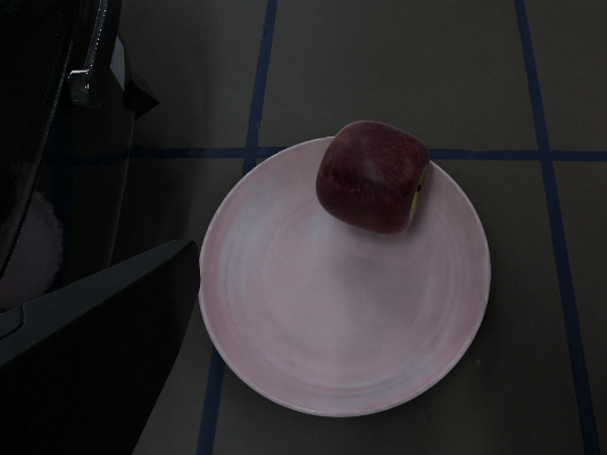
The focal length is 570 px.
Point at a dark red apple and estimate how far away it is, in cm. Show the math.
Pixel: (385, 196)
Edge pixels: (354, 227), (388, 125)
Size in pixels = √((388 - 354)² + (227 - 125)²) = 108 px
True size ≈ 7.3 cm
Distance from the camera = focal length · true size / size in pixels = 570 · 7.3 / 108 = 38.5 cm
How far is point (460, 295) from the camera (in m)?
0.39
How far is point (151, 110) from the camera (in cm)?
48.1
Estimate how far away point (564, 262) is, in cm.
41.8
